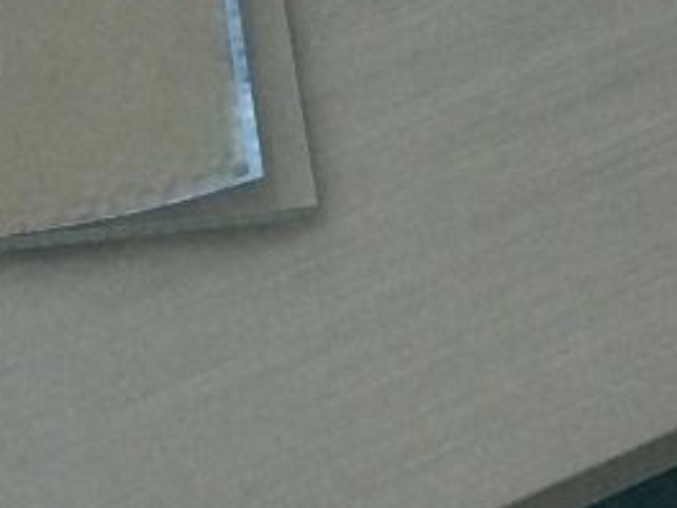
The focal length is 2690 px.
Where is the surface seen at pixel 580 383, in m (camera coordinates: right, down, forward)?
(0.060, 0.032, 0.661)

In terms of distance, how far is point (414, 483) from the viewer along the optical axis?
645 mm

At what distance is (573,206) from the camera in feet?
2.256

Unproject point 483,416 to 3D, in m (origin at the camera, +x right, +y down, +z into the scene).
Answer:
(0.035, 0.040, 0.655)

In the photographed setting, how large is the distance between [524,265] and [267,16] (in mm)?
96

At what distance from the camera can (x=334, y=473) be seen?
2.116ft

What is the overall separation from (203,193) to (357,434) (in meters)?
0.070

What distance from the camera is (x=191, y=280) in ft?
2.197

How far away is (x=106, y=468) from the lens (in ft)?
2.107

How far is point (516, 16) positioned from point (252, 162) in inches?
3.79

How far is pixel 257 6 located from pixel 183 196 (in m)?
0.071

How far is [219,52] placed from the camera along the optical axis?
2.223 ft

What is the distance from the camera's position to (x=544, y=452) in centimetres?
65.1

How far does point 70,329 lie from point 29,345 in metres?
0.011

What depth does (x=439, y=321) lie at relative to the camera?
0.668 metres

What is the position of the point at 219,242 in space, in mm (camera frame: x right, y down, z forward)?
(-30, -3, 676)

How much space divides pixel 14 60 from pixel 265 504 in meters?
0.135

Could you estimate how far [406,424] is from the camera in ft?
2.142
